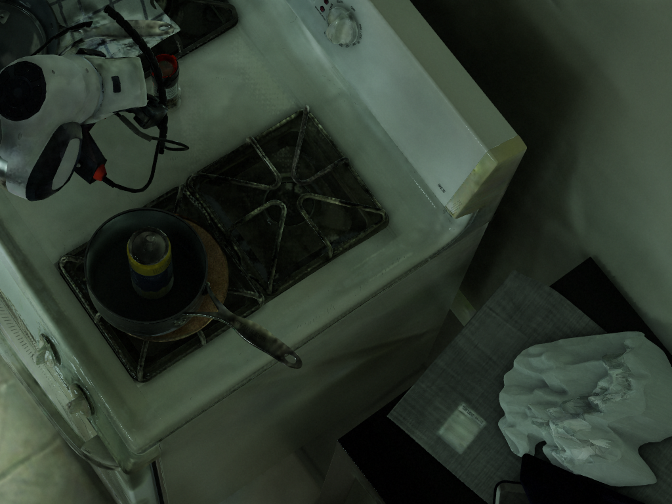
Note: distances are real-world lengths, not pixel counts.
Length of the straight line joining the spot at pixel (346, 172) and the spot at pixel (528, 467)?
51 cm
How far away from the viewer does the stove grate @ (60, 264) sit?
205 cm
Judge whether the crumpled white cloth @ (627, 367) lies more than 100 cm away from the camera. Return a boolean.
true
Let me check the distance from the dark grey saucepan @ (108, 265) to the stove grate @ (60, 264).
8 cm
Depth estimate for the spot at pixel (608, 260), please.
229 cm
